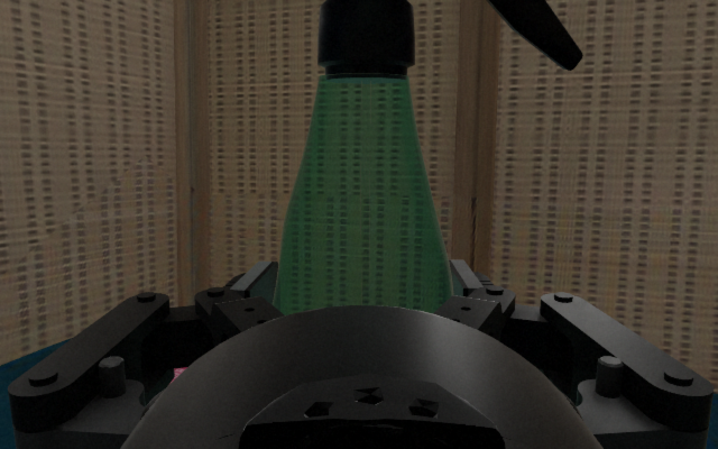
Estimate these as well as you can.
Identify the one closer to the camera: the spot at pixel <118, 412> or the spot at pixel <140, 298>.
the spot at pixel <118, 412>

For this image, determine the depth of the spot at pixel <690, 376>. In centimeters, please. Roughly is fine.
approx. 10 centimetres

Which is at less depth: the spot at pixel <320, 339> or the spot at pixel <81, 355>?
the spot at pixel <320, 339>

